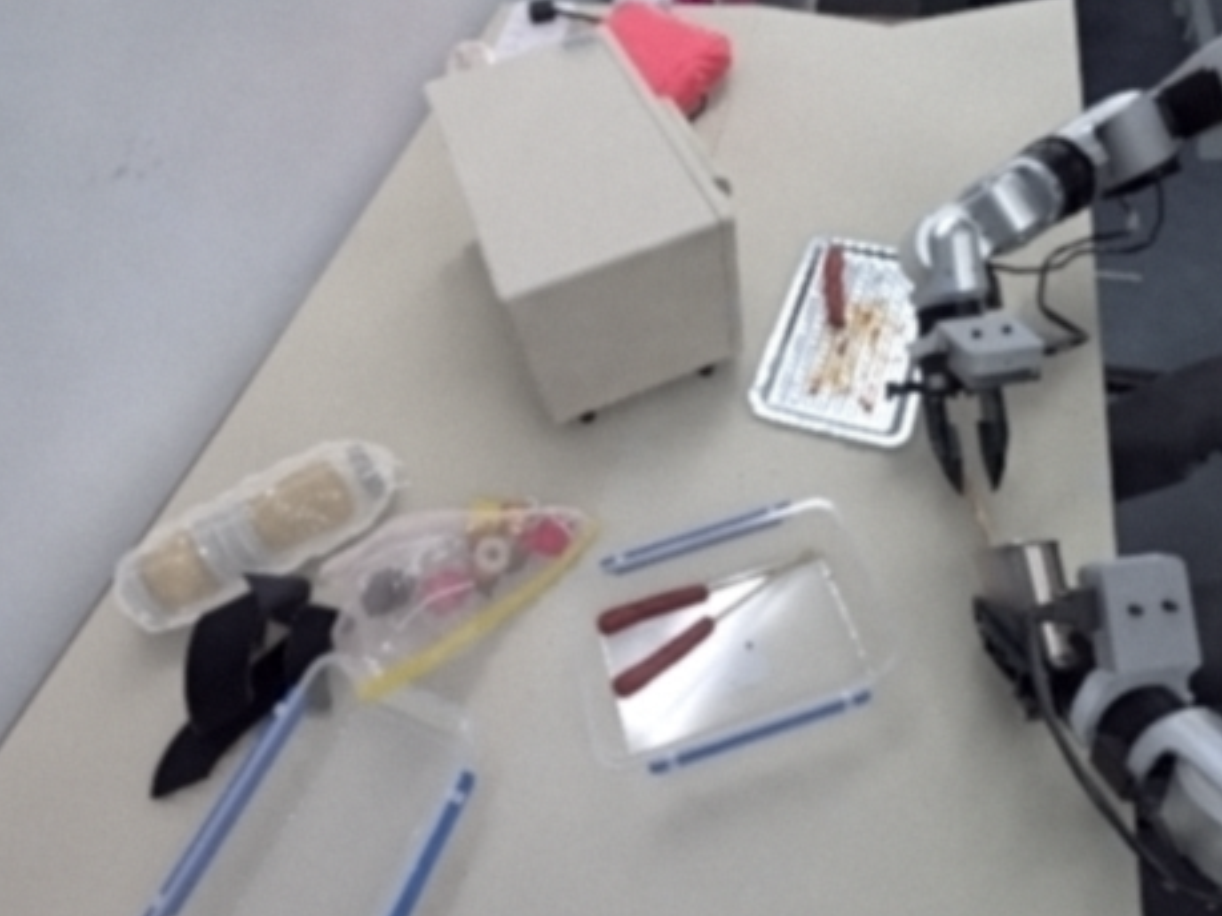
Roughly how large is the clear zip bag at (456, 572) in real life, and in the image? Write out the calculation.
Physical span ≈ 18.4 cm
Edge pixels: (333, 632), (580, 512)
Span in pixels = sqrt((580 - 333)^2 + (632 - 512)^2) = 275 px
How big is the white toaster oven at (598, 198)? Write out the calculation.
Physical span ≈ 32.7 cm
Edge pixels: (543, 45), (664, 380)
Span in pixels = sqrt((664 - 543)^2 + (380 - 45)^2) = 356 px
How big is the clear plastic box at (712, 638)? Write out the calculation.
Physical span ≈ 20.2 cm
Edge pixels: (578, 683), (873, 585)
Span in pixels = sqrt((873 - 578)^2 + (683 - 585)^2) = 311 px
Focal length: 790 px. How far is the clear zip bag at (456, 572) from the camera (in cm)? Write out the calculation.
Distance = focal length * physical span / span in pixels = 790 * 18.4 / 275 = 52.9 cm
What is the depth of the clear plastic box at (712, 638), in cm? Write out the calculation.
Distance = focal length * physical span / span in pixels = 790 * 20.2 / 311 = 51.3 cm
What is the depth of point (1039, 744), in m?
0.510
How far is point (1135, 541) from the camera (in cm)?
135.5
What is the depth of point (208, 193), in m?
0.720
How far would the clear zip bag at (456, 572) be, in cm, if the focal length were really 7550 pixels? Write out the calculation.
Distance = focal length * physical span / span in pixels = 7550 * 18.4 / 275 = 505.2 cm
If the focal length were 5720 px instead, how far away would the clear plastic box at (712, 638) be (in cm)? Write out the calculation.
Distance = focal length * physical span / span in pixels = 5720 * 20.2 / 311 = 371.5 cm
